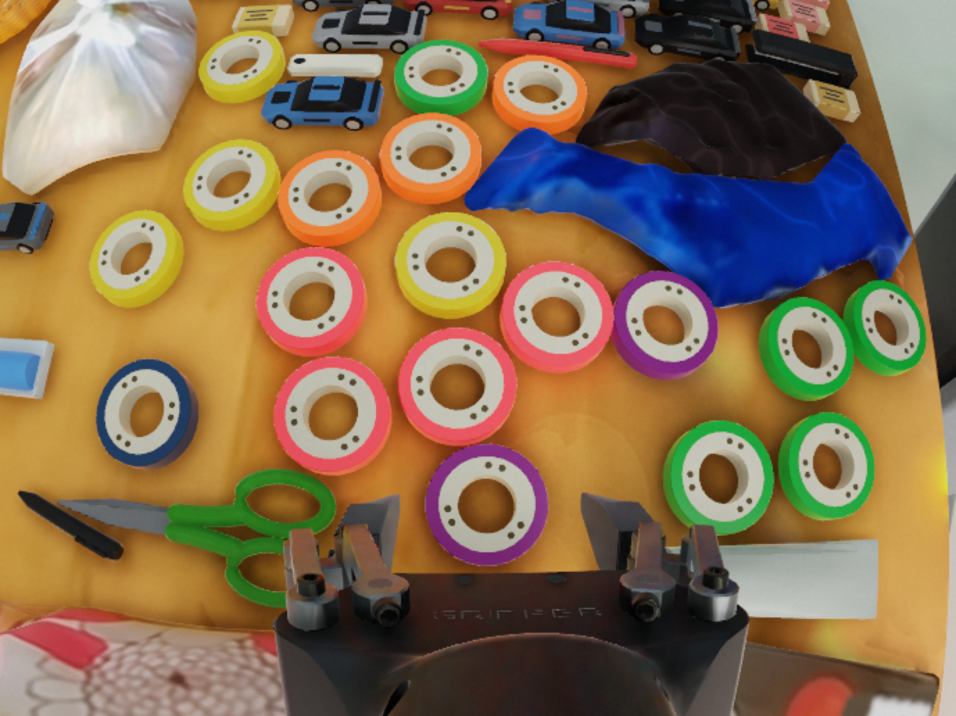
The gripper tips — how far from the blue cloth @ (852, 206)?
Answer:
26.4 cm
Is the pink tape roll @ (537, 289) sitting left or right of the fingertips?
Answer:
right
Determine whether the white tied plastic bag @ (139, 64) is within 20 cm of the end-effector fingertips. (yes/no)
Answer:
no
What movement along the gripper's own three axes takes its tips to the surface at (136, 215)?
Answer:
18.4 cm to the left, 12.1 cm up and 9.6 cm forward
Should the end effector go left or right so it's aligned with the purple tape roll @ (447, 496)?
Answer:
left
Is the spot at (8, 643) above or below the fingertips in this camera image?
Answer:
below
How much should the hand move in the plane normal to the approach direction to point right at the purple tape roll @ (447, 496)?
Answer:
1.7 cm to the left and 1.1 cm down
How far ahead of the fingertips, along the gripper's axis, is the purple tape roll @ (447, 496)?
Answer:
4.0 cm
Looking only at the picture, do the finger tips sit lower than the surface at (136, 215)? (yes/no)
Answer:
yes
